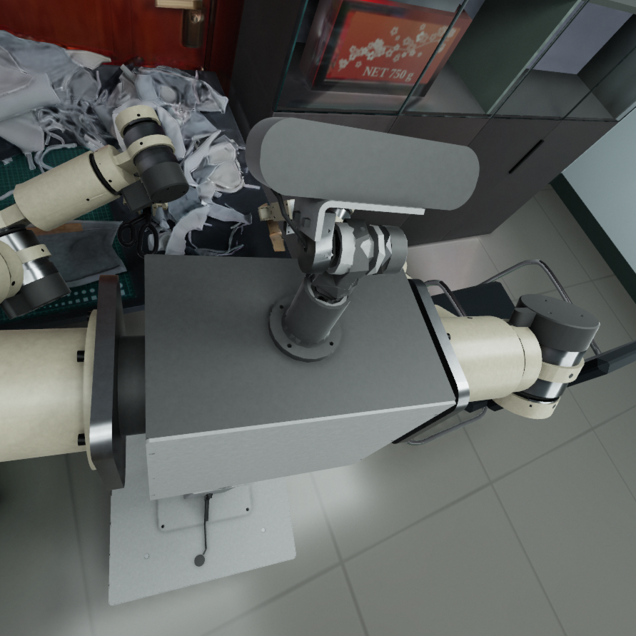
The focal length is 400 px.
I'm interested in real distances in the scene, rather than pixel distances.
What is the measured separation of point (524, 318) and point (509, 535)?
163.2 cm

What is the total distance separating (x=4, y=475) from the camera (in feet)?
4.19

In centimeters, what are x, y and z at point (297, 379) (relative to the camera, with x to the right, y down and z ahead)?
(-1.8, 5.4, 35.8)

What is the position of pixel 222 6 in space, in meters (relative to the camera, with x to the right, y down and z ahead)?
(-0.281, -0.915, 1.155)

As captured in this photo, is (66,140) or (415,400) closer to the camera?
(415,400)

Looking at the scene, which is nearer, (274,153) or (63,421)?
(274,153)

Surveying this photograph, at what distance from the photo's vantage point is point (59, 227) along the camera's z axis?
888mm

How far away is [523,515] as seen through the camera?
1.86 m

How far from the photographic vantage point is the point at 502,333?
1.780 feet

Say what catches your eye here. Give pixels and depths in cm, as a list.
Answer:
- black scissors (147, 223): 83.6 cm
- cabinet (500, 39): 119.3 cm
- light grey fabric (9, 93): 91.1 cm

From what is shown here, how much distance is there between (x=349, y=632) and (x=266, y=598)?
318 mm

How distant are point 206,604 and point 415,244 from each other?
1.96 m

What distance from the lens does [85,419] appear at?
1.081 feet

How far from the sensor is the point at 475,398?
543 mm

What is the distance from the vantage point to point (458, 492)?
1.79 m

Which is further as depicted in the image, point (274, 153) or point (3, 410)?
point (3, 410)

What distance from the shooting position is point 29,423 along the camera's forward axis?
13.02 inches

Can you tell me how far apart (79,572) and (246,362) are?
1.34m
